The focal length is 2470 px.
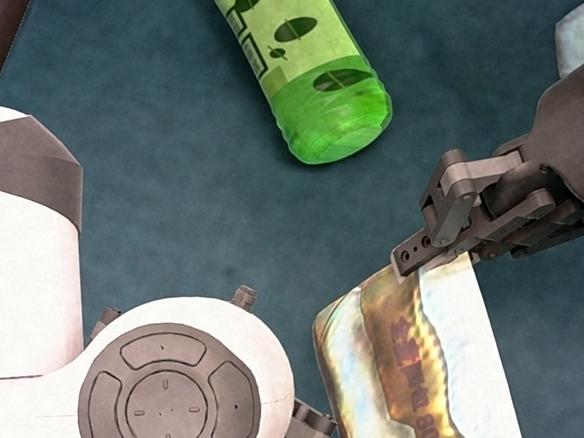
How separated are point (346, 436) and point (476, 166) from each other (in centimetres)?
17.9

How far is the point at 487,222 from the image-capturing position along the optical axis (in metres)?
1.246

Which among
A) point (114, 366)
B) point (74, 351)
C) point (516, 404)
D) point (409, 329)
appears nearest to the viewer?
point (114, 366)

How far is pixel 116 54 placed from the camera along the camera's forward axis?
1.468m

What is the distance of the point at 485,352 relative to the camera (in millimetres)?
1262

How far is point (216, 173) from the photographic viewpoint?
144.5 cm

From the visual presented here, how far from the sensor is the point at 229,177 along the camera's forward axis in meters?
1.444

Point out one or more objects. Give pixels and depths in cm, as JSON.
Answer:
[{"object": "green drink bottle", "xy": [333, 84], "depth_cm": 139.0}]

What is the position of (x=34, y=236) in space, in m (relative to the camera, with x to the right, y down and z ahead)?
(-0.104, 0.007, 1.004)

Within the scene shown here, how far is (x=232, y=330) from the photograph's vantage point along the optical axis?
38.53 inches

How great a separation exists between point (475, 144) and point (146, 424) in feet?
1.731

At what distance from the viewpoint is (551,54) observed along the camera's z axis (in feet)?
4.769

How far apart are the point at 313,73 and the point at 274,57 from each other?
0.087ft

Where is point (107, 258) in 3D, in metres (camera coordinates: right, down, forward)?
(-0.107, 0.023, 1.435)

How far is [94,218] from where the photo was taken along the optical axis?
4.730 ft

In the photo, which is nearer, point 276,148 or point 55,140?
point 55,140

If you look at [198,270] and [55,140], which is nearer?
[55,140]

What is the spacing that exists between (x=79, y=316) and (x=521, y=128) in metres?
0.477
